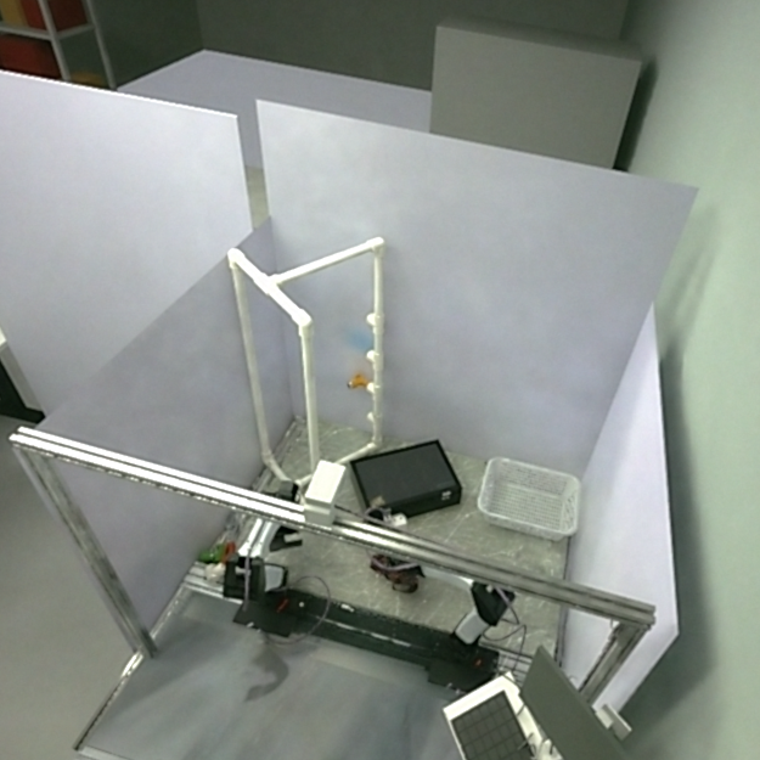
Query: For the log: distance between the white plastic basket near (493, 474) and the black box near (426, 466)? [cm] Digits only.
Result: 26
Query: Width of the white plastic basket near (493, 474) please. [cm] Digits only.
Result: 35
